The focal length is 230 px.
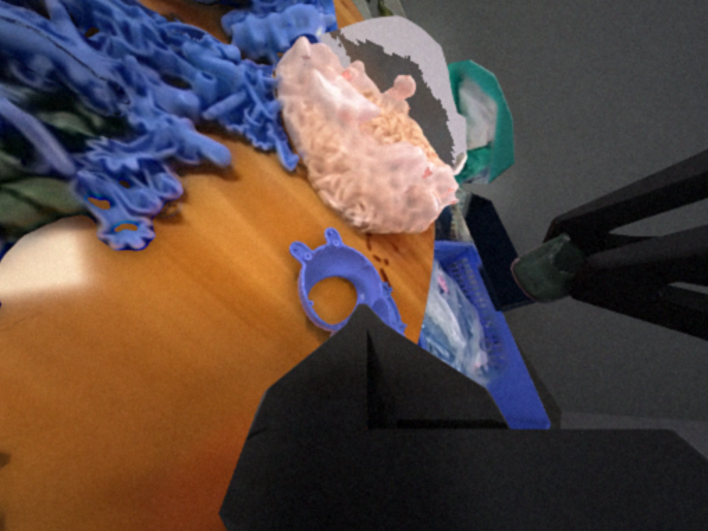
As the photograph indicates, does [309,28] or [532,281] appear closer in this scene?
[532,281]

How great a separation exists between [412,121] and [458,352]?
836 mm

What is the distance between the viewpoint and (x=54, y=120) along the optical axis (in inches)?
4.08

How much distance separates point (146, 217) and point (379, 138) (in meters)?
0.23

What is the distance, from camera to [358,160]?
0.17m

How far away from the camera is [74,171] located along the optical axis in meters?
0.11

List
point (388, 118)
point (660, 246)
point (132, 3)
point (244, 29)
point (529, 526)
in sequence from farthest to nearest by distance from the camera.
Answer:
point (388, 118)
point (244, 29)
point (132, 3)
point (660, 246)
point (529, 526)

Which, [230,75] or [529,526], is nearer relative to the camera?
[529,526]

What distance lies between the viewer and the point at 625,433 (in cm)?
3.6

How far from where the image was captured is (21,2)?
122 mm

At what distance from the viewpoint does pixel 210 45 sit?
6.13 inches

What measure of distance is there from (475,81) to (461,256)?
74.2 cm

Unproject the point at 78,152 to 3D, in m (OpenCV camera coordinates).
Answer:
(-0.131, -0.054, 0.109)

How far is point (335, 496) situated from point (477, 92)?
0.93m

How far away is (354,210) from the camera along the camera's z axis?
19.5 cm

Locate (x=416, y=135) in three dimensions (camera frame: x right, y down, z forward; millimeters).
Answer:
(77, -160, 283)

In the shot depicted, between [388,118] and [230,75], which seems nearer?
[230,75]

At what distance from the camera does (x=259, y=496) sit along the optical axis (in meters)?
0.03

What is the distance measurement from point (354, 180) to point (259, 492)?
180 millimetres

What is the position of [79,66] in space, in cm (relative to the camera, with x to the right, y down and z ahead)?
(-12.8, -9.4, 10.8)

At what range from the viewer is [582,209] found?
66 millimetres

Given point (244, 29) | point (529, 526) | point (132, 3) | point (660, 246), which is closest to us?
point (529, 526)
